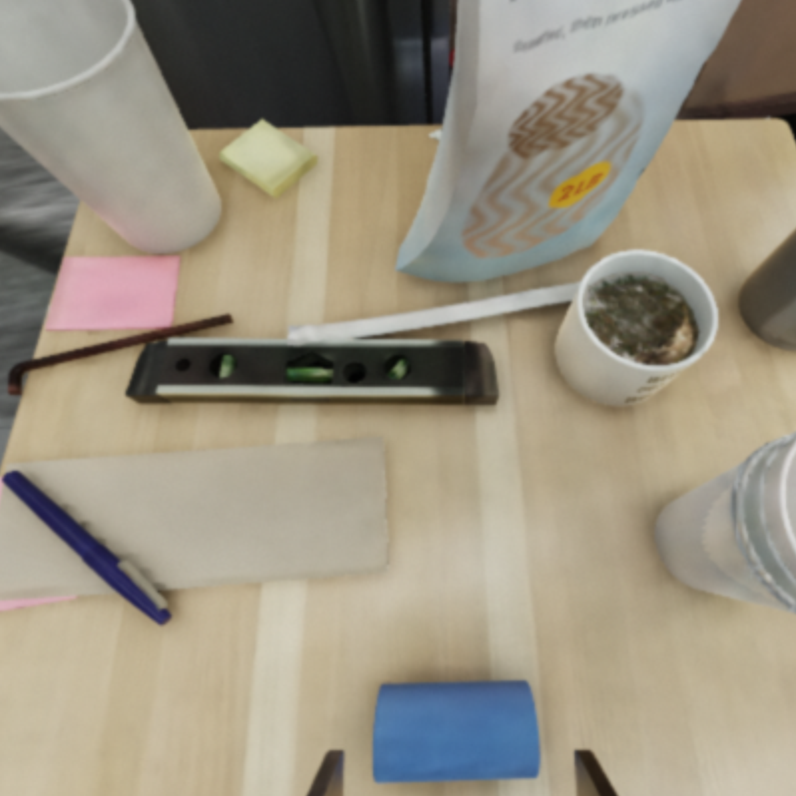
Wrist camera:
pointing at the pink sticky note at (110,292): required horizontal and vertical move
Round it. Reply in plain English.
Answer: Needs 25 cm to the left and 25 cm up to point at the pink sticky note at (110,292).
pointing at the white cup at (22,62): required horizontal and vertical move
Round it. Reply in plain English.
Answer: Needs 26 cm to the left and 36 cm up to point at the white cup at (22,62).
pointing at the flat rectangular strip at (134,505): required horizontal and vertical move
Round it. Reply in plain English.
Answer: Needs 19 cm to the left and 10 cm up to point at the flat rectangular strip at (134,505).
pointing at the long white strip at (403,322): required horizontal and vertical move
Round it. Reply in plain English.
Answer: Needs 3 cm to the left and 22 cm up to point at the long white strip at (403,322).
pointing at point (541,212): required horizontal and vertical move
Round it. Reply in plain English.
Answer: Needs 5 cm to the right and 26 cm up to point at point (541,212).
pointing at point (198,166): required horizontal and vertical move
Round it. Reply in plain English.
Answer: Needs 18 cm to the left and 33 cm up to point at point (198,166).
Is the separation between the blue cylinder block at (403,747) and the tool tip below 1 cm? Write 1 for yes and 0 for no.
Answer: 0
